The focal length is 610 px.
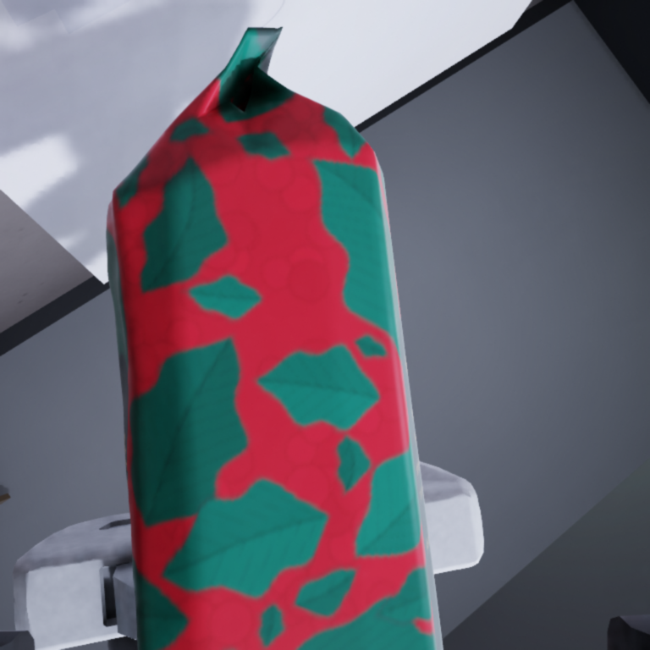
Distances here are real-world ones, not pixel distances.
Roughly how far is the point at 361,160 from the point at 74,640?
0.691ft

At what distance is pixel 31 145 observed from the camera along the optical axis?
1.518 ft

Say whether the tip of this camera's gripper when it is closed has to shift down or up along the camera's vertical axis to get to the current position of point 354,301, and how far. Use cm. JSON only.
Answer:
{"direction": "up", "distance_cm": 5.3}

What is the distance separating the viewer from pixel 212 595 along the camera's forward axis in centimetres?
13.7

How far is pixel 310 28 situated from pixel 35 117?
270 millimetres

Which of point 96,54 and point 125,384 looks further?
point 96,54

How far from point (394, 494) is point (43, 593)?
163mm

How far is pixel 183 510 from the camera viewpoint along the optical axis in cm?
13.9

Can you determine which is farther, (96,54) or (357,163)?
(96,54)

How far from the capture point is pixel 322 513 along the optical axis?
144mm

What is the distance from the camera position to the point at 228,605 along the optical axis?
0.452 ft

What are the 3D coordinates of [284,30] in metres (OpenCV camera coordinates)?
(-0.036, -0.264, 0.548)

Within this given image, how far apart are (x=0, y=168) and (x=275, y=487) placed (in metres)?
0.427

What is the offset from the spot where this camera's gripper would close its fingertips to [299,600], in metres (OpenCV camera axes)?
(-0.006, 0.016, 0.056)

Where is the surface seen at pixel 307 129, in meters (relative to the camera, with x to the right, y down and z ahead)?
(-0.004, -0.049, 0.153)

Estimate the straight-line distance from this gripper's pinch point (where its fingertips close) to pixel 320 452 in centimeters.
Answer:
6.3

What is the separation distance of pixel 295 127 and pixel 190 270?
0.045 m

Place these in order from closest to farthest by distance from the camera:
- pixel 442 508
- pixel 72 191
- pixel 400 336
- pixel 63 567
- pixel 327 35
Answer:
pixel 400 336 → pixel 63 567 → pixel 442 508 → pixel 72 191 → pixel 327 35

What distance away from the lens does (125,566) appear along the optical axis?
0.241 meters

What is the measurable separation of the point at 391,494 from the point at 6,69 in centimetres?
36.8

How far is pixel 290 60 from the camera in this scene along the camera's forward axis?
608 mm

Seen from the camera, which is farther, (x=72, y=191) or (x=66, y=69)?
(x=72, y=191)

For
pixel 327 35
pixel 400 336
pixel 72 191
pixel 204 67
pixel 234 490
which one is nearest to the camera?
pixel 234 490

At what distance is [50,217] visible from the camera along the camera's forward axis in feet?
1.919

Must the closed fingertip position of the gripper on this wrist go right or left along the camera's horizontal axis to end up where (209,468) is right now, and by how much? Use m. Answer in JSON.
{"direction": "left", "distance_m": 0.026}

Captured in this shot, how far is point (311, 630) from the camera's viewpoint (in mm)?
141

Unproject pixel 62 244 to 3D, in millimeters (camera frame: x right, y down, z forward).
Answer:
(-282, -87, 655)
